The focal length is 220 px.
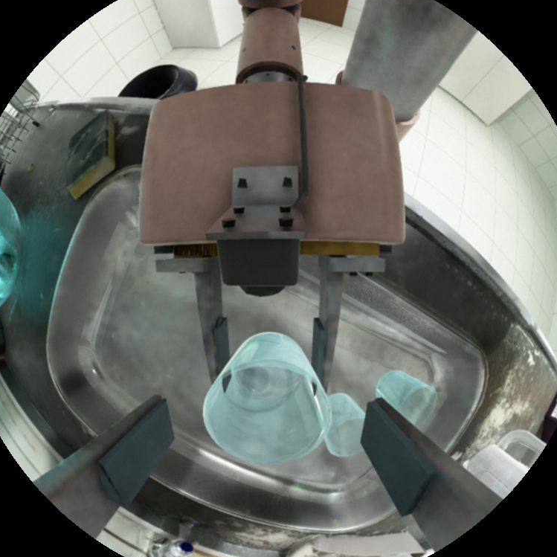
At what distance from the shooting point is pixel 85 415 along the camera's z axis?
0.560 feet

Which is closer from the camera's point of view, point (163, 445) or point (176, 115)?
point (163, 445)

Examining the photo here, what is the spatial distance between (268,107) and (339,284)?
0.092 metres

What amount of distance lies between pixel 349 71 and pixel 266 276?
39.6 centimetres

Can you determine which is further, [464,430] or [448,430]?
[448,430]

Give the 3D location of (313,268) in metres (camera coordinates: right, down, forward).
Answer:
(0.034, -0.010, 0.212)

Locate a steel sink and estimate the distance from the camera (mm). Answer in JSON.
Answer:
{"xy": [84, 269], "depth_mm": 206}

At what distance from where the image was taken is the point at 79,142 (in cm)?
16.3

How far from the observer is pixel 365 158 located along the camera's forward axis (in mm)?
84

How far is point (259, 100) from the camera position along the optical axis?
0.080 metres

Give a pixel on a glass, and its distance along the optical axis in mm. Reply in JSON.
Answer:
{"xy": [285, 430], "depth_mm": 104}

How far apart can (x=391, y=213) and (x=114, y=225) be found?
30.7 cm

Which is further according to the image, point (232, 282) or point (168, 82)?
point (168, 82)

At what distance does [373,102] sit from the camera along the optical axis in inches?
3.10

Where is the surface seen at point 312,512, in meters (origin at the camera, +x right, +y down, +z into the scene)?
(0.053, 0.351, 0.191)

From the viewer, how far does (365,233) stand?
89mm

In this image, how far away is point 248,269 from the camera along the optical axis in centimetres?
6.3

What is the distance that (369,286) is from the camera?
0.177 metres

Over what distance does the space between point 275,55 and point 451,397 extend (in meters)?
0.416
